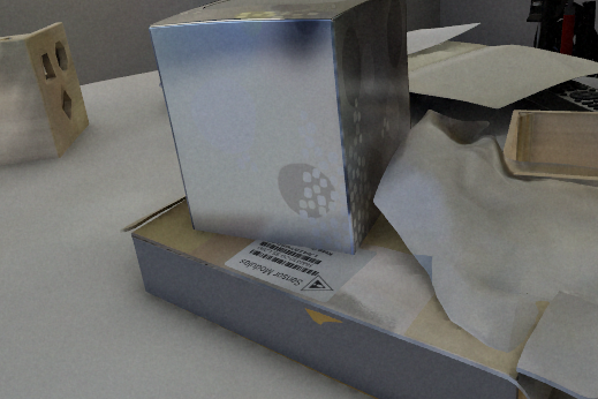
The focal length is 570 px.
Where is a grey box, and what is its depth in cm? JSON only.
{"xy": [289, 111], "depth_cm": 28.6}
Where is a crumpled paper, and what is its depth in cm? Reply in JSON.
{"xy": [593, 247], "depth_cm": 27.9}
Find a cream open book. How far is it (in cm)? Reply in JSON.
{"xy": [496, 67], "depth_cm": 66.8}
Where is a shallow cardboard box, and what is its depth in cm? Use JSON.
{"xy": [423, 374], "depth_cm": 25.0}
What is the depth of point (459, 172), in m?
0.33
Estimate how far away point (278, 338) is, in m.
0.31
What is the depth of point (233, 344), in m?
0.33
